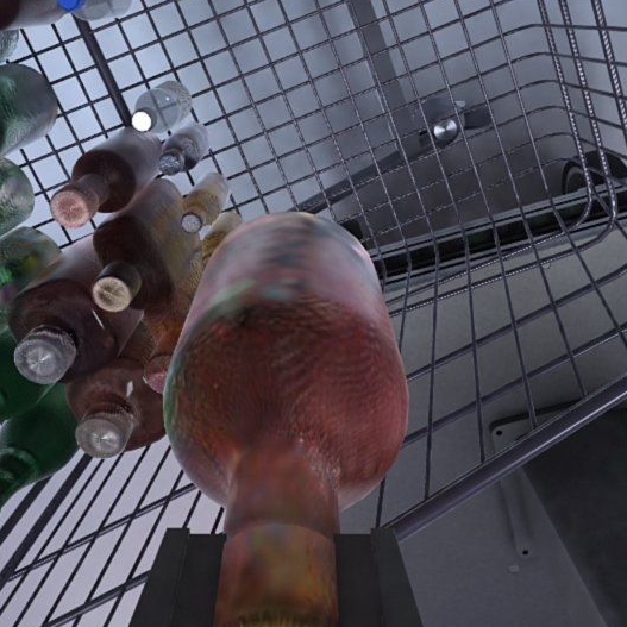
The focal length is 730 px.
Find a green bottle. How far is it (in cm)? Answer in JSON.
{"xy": [7, 112], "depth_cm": 52.4}
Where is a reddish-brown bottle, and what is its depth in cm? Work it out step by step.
Pixel: (303, 338)
Edges: (164, 421), (407, 421)
Size in the image = 407 - 164 = 243 px
Real size: about 6.7 cm
Depth = focal length * real size / size in the image = 730 * 6.7 / 243 = 20.1 cm
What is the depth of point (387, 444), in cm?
19.7
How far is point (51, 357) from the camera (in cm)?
51.8
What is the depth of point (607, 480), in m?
0.656
